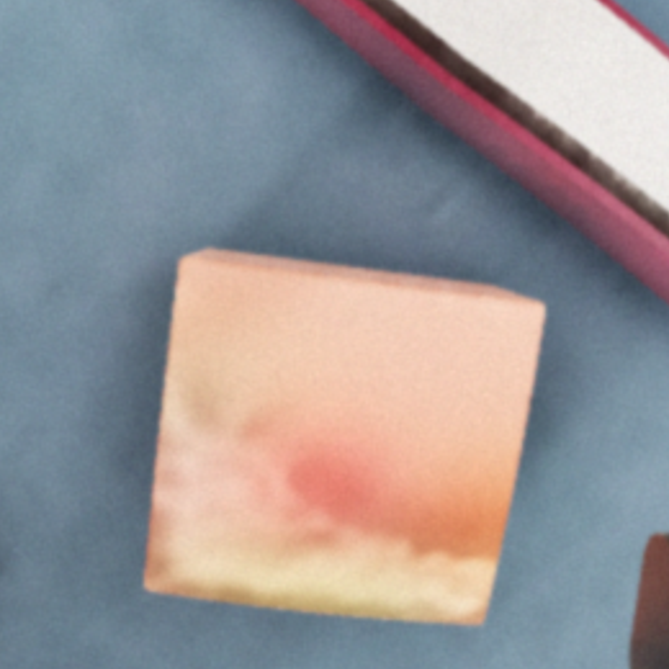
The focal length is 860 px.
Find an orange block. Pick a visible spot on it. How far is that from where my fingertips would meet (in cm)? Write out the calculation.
Where the fingertips would meet: at (292, 598), depth ≈ 10.0 cm
Orange block: at (392, 382), depth ≈ 13.0 cm
Forward = object depth - fingertip depth = 13.0 - 10.0 = 3.0 cm
Right of the fingertips ≈ 1.6 cm
Down from the fingertips ≈ -2.3 cm
Distance = √(forward² + right² + down²) = √(3.0² + 1.6² + (-2.3)²) = 4.1 cm
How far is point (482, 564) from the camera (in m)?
0.13
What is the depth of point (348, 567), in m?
0.13
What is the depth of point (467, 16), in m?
0.14
